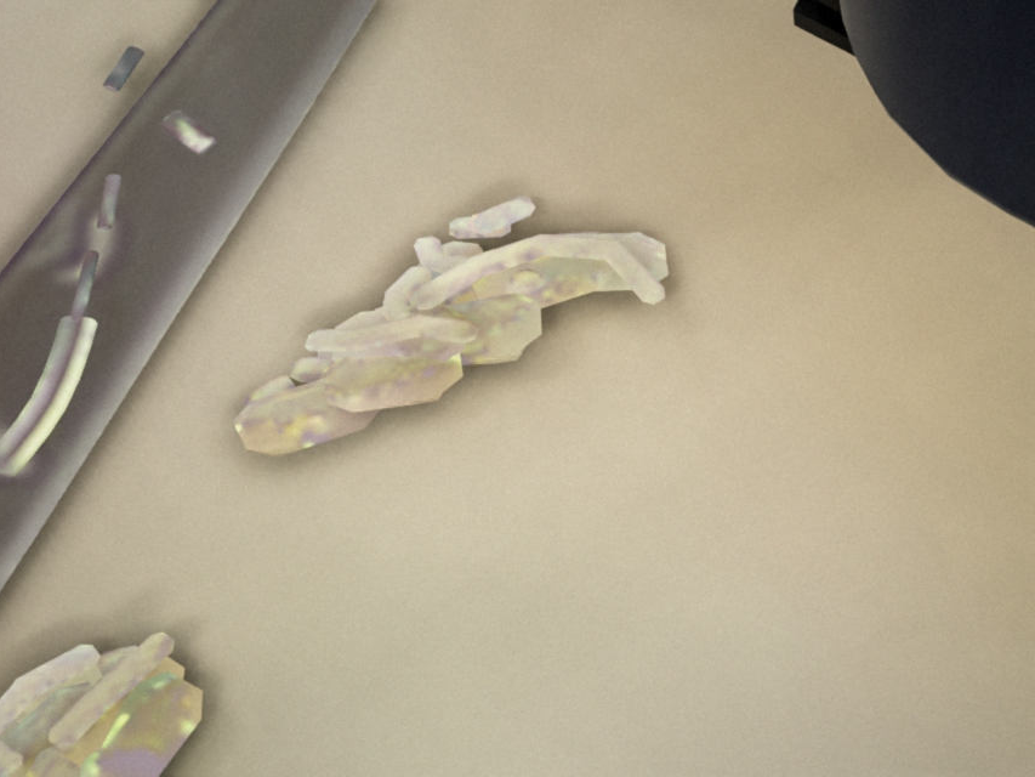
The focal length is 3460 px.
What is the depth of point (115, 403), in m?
0.418
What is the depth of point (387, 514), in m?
0.414
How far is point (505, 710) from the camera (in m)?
0.398
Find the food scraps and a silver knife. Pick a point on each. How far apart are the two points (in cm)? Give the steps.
Food scraps: at (471, 290), depth ≈ 42.6 cm
Silver knife: at (199, 140), depth ≈ 44.0 cm
Offset in the image plane ≈ 3.9 cm
Depth offset = 44.0 − 42.6 = 1.4 cm
Straight-line distance = √(offset in the image plane² + depth offset²) = √(3.9² + 1.4²) = 4.1 cm
